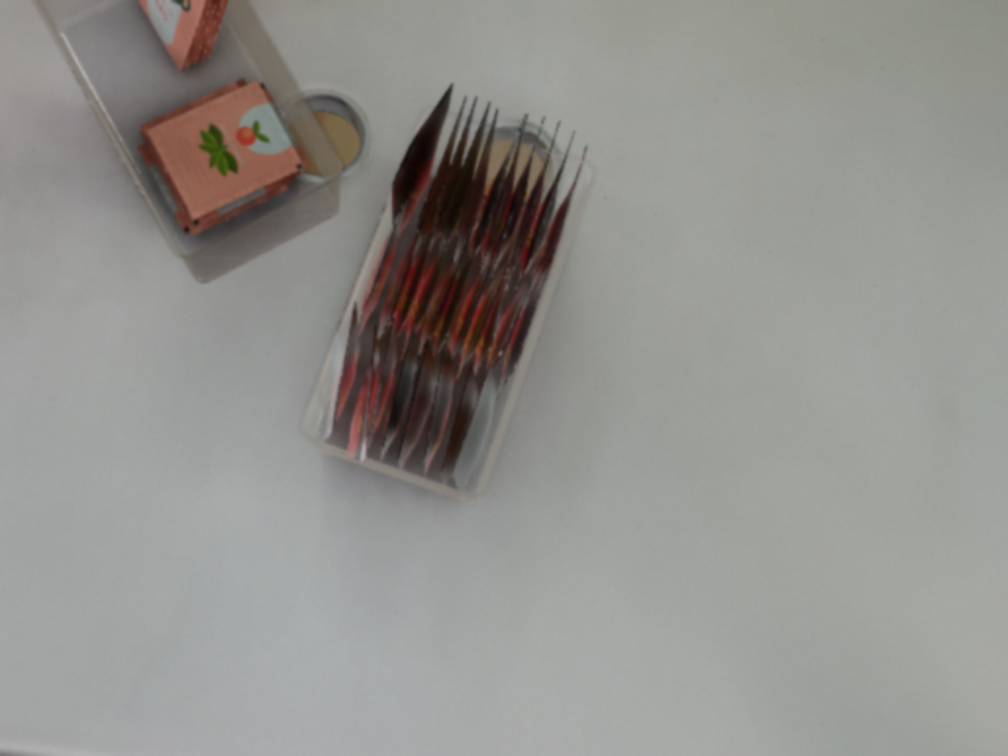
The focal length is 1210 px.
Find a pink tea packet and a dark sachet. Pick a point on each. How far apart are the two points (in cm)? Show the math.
Pink tea packet: at (243, 139), depth ≈ 74.3 cm
Dark sachet: at (422, 161), depth ≈ 72.0 cm
Gap in the image plane ≈ 11.4 cm
Depth gap = 74.3 - 72.0 = 2.3 cm
Total distance = sqrt(gap in the image plane^2 + depth gap^2) = sqrt(11.4^2 + 2.3^2) = 11.6 cm
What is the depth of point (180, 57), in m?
0.775
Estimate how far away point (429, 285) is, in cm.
66.8
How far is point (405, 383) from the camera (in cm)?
68.1
